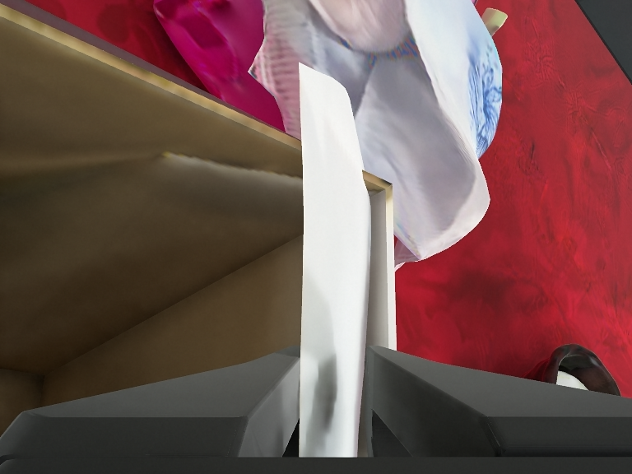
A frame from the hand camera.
Tell me how far it is between point [20, 31] and point [72, 21].
[A] 189 mm [B] 328 mm
Answer: B
Tell me how far it is between point [401, 355] and point [401, 155].
[A] 479 mm [B] 233 mm
Answer: B
Tell me how far it is between point [604, 291] and point [370, 447].
[A] 3830 mm [B] 1265 mm [C] 2201 mm [D] 727 mm
Answer: D
Does point [534, 311] lie farther from the camera than point [72, 21]?
[A] No [B] Yes
Answer: B
Estimate the camera's range to point [401, 155].
[A] 157 mm [B] 326 mm
Answer: B
